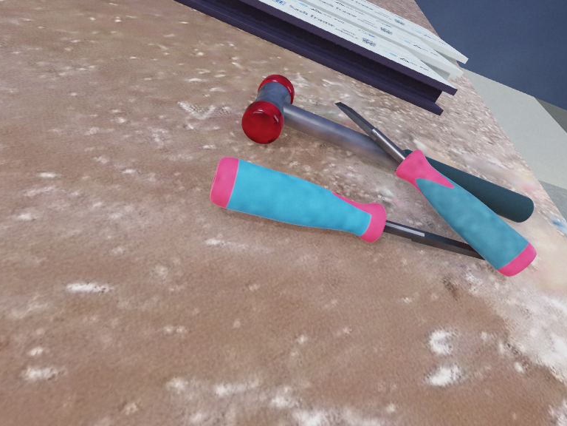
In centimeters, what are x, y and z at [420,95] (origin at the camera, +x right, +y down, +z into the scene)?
(18.4, -15.8, 45.3)

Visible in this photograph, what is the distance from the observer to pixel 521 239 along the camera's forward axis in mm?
243

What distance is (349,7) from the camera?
526 millimetres

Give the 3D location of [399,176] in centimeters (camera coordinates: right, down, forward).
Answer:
(9.8, -3.1, 28.7)

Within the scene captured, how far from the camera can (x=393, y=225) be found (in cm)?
24.5

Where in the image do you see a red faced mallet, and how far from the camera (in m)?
(269, 126), 0.275 m

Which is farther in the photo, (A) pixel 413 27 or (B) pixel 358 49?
(A) pixel 413 27

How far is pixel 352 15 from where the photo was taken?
0.500 meters

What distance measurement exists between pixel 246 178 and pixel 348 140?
13.0cm

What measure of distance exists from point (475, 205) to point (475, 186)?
6.3cm

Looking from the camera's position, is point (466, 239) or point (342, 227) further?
point (466, 239)

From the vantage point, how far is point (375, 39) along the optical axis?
0.457 meters

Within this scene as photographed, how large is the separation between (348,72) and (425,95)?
0.355 ft

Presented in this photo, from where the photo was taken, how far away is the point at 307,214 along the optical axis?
218 millimetres

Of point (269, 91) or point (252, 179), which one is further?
point (269, 91)

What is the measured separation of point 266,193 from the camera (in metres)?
0.208

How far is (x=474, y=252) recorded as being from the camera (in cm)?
26.6

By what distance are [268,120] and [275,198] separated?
88 millimetres
